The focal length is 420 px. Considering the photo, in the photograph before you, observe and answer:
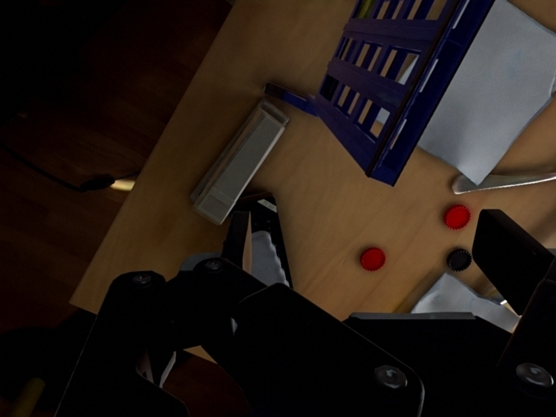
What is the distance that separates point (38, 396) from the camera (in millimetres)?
1384

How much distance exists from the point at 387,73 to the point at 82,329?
1458 mm

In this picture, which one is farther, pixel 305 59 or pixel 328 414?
pixel 305 59

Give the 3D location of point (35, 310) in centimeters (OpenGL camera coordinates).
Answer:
(-79.6, -33.4, -139.3)

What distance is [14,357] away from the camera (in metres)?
1.406

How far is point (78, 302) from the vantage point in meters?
0.532

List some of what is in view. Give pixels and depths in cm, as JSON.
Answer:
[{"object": "metal fork", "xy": [467, 185], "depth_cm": 51.2}, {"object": "blue grid rack", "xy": [408, 95], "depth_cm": 21.4}, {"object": "red disc", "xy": [367, 258], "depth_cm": 53.9}, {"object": "black disc", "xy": [459, 264], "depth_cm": 55.6}]

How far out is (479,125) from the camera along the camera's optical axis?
473 mm

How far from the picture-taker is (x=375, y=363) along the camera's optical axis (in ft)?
0.254

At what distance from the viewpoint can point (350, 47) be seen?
38.7 cm

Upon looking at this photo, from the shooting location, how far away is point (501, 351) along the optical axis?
0.089 meters

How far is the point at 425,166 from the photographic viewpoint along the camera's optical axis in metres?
0.499

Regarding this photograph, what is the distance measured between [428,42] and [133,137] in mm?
1094

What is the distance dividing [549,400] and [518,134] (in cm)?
49.2

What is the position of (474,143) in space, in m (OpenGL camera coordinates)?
(0.220, 0.073, -0.476)

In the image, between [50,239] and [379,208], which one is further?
[50,239]

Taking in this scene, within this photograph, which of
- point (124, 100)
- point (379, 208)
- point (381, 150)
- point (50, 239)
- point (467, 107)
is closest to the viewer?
point (381, 150)

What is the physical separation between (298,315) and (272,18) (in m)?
0.390
